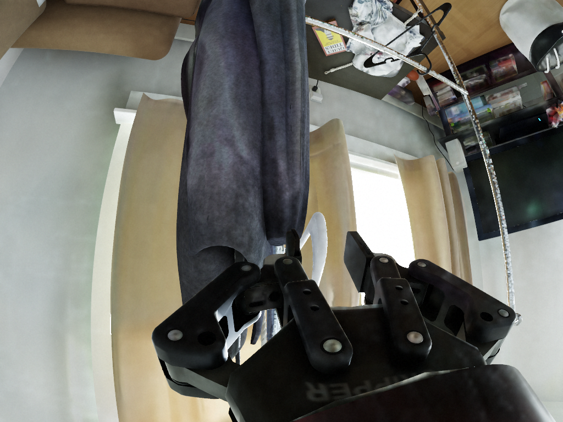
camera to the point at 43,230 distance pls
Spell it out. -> Eighty-one centimetres.
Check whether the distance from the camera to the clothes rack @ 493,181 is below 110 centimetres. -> Yes.
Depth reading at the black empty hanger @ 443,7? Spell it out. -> Sixty-three centimetres.
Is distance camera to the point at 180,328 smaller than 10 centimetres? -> Yes.
